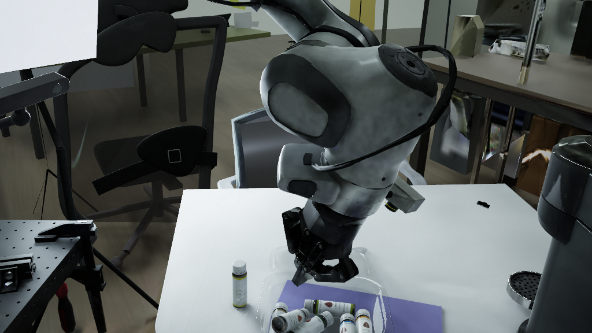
Compute the depth of the white bottle at (242,281) in camera coordinates. In cm, please. No need to be exact.
77 cm.
Which lies at the greater depth: point (472,89) or point (58,161)?
Point (472,89).
Is point (74,56) out past 200 cm from the camera?
No.
